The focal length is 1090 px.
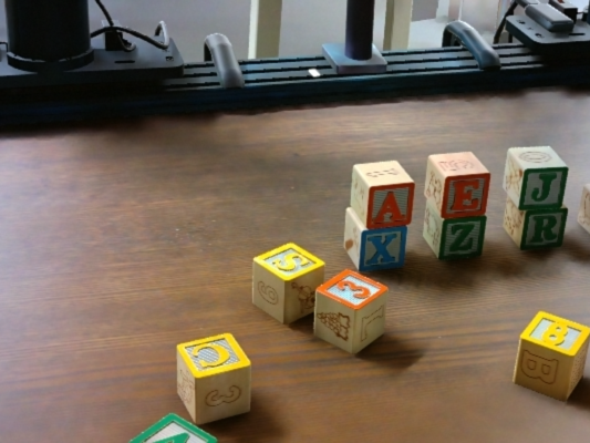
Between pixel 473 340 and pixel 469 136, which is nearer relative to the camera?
pixel 473 340

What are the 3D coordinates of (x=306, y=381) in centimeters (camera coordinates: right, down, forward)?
(0.6, 8.5, 57.5)

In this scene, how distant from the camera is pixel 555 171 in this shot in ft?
2.21

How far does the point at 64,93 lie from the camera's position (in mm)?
852

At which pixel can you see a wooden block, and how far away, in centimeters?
(293, 276), 60.7 centimeters

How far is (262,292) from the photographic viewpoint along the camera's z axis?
24.58 inches

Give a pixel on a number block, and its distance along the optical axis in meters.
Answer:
(348, 311), 0.586 meters

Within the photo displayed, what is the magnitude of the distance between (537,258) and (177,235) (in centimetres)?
23.2

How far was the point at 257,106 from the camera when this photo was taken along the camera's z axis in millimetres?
886

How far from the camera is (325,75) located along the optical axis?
2.960 ft

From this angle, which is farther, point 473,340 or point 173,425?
point 473,340

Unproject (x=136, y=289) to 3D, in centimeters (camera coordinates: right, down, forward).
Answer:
(-9.4, 4.0, 64.6)

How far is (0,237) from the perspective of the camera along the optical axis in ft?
2.27

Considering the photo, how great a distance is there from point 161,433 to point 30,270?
207 mm

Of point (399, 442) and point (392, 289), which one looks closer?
point (399, 442)

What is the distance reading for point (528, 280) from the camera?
0.67m

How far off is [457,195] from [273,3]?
57.21 inches

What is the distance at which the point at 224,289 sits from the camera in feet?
2.13

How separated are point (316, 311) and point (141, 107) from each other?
0.32 m
